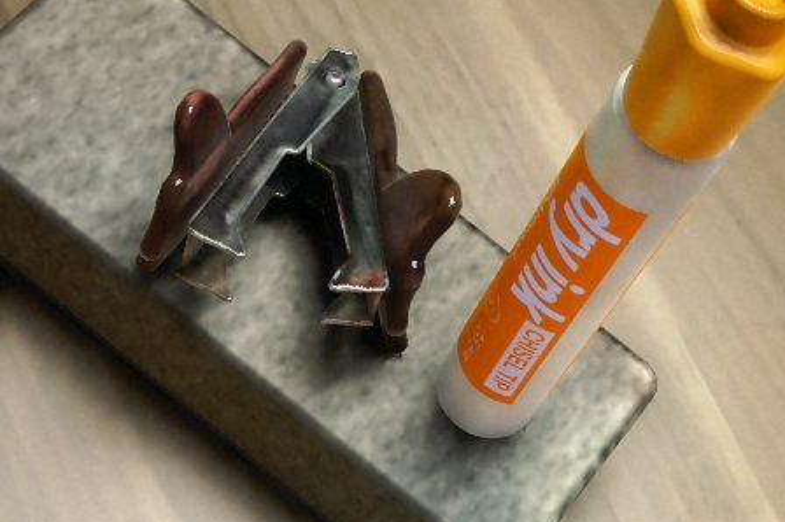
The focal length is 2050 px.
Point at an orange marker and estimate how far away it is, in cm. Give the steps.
Pixel: (558, 275)
Endpoints: (523, 231), (621, 297)
Size in pixels = sqrt((621 - 523)**2 + (297 - 231)**2) = 118 px
Physical size ~ 1.7 cm
Depth = focal length * physical size / size in pixels = 2050 * 1.7 / 118 = 29.5 cm
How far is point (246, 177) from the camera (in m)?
0.326
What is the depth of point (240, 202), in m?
0.322
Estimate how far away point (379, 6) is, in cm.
40.6
